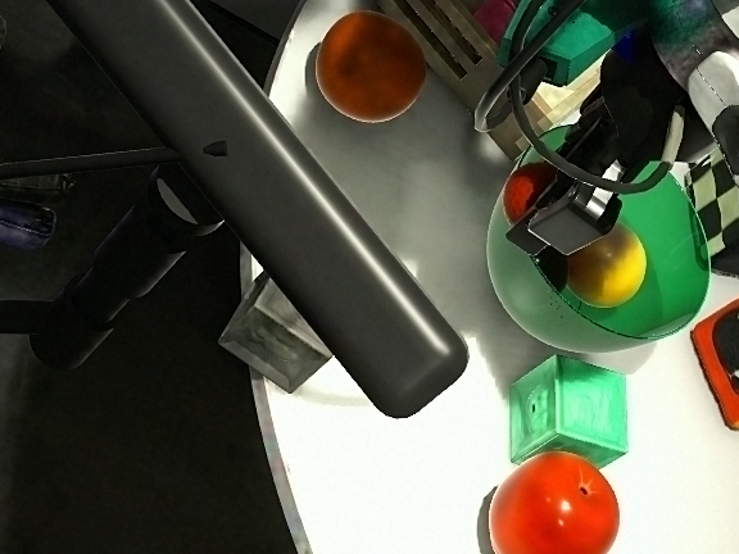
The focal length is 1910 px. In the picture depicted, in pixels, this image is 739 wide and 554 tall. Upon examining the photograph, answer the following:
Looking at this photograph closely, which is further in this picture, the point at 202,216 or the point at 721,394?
the point at 721,394

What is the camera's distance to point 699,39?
90.8 centimetres

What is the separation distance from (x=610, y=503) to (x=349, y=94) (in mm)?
305

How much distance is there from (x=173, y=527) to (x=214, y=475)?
0.078 meters

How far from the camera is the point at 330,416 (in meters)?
1.137

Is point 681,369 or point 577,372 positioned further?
point 681,369

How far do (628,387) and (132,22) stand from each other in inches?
31.38

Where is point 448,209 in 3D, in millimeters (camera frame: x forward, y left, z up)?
(1258, -52, 44)

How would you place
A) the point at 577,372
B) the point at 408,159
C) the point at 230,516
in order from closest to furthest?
the point at 577,372, the point at 408,159, the point at 230,516

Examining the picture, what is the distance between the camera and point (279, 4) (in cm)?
219.4

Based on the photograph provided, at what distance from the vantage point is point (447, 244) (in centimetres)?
124.4

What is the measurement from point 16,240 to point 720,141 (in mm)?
437

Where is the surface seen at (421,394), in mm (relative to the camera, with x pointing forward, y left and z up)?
(516, -14, -32)

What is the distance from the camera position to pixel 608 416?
46.33 inches

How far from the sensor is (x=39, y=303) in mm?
602

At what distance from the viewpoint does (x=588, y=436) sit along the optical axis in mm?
1159

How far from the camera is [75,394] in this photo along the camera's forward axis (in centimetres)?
191.6
